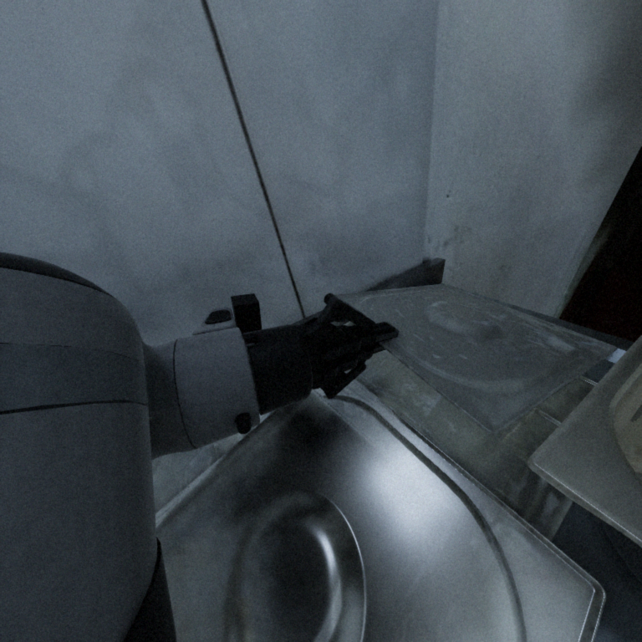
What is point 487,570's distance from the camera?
146 millimetres

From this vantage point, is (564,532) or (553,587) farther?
(564,532)

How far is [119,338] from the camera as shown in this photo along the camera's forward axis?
0.287 ft

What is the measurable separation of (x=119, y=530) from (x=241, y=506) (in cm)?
18.4

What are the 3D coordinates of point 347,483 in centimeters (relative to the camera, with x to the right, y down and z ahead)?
(2.5, 15.5, 20.0)

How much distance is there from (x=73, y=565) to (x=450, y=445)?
0.878 feet

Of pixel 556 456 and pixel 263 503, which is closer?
pixel 556 456

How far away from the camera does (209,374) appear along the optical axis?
142mm

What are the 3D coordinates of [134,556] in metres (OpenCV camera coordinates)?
(-0.060, 0.075, 0.067)

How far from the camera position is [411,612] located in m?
0.14

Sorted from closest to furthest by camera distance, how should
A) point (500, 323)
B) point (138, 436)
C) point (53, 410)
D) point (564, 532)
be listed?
1. point (53, 410)
2. point (138, 436)
3. point (564, 532)
4. point (500, 323)

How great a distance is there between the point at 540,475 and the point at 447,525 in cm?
8.0

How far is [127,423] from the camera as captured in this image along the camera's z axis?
80mm

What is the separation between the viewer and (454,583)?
0.15 metres

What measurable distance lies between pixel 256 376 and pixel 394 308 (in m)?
0.24

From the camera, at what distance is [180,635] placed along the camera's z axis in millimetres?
158

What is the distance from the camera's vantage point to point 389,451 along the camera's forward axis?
0.21 metres

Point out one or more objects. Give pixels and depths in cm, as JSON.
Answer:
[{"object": "rectangular lid", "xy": [505, 380], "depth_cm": 20.1}]
